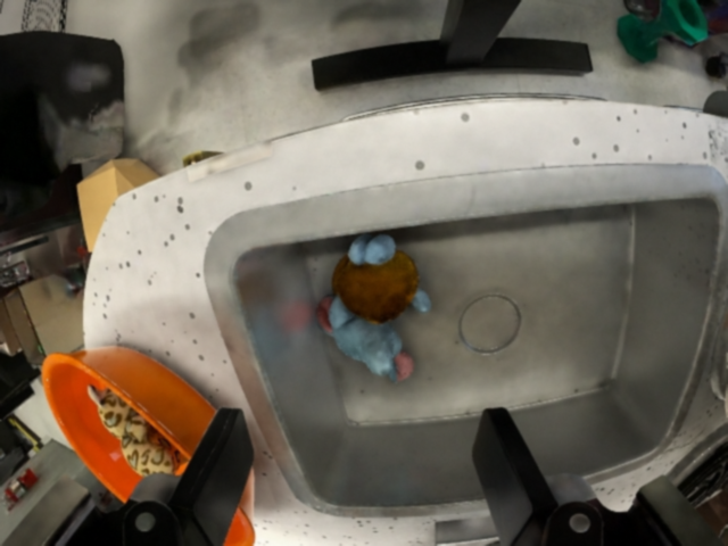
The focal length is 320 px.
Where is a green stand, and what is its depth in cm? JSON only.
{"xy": [643, 38], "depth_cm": 40.0}
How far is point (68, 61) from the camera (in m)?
0.419
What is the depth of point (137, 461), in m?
0.114
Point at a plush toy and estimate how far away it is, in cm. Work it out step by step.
Pixel: (364, 303)
Edges: (355, 359), (402, 252)
Size in the image = √((402 − 355)² + (359 − 252)²) = 117 px
Actual size ≈ 5.9 cm
Distance = focal length × actual size / size in the image = 320 × 5.9 / 117 = 16.1 cm
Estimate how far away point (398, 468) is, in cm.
17.9
